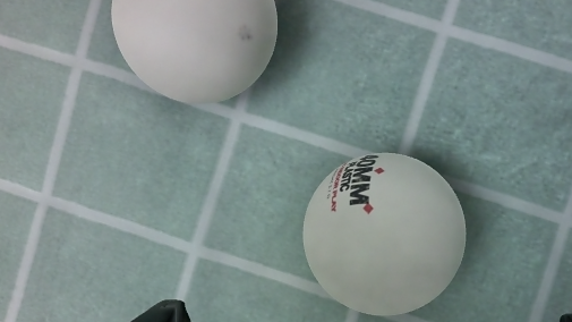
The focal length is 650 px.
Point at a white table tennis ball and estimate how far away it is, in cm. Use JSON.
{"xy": [374, 239], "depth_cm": 14.1}
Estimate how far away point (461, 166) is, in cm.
17.8
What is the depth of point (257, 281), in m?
0.184
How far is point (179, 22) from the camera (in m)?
0.144
